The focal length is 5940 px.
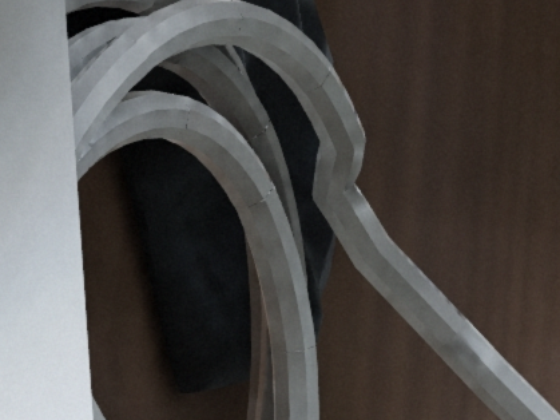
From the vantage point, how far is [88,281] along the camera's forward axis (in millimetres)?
537

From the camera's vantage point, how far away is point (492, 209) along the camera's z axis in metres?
0.63

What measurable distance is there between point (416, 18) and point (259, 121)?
87mm

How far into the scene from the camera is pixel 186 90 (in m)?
0.54

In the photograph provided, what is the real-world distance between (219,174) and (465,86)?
0.11m

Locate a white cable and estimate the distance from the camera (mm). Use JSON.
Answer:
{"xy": [207, 32], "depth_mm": 509}

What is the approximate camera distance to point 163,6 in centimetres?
51.9

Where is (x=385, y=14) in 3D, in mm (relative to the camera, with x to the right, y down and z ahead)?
(11, -20, 603)

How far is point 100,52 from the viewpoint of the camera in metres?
0.50

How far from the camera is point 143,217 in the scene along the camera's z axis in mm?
545

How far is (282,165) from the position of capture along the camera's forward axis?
530 millimetres

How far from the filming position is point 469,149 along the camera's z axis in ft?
2.05

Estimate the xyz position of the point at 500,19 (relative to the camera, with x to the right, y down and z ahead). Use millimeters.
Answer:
(23, -20, 633)
